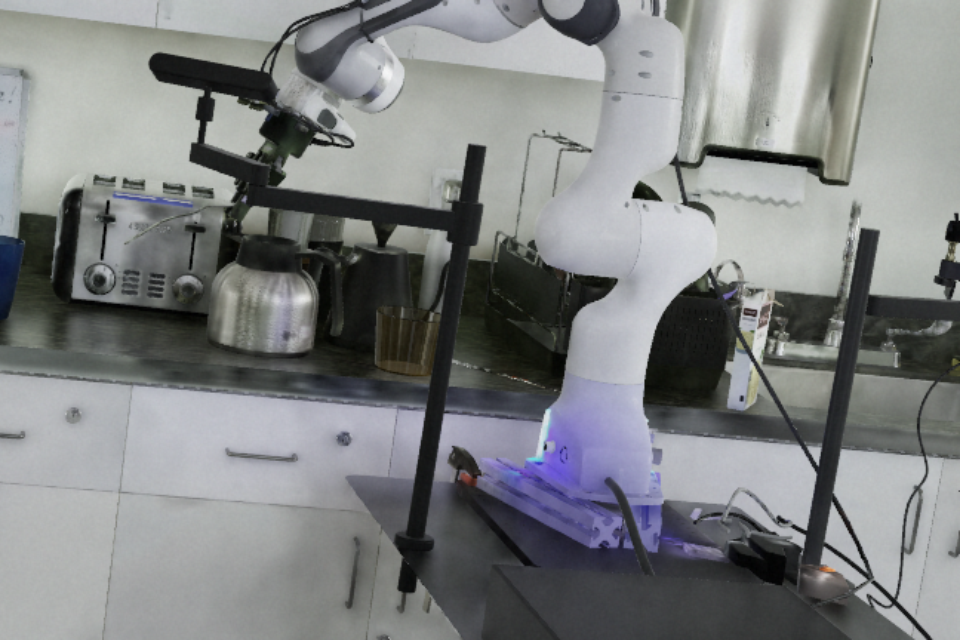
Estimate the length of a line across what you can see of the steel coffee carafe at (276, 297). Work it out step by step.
Real size ≈ 19.9 cm
Opposite edges: (211, 289), (341, 305)
Size in pixels = √((341 - 211)² + (305 - 289)²) = 131 px
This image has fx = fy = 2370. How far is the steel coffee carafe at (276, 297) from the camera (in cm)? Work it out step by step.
Depth = focal length · real size / size in pixels = 2370 · 19.9 / 131 = 360.0 cm
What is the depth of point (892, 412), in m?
4.194
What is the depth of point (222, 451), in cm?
349.9
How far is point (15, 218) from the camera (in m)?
3.880
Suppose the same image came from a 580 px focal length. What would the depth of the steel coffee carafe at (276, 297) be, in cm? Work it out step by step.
Depth = focal length · real size / size in pixels = 580 · 19.9 / 131 = 88.1 cm
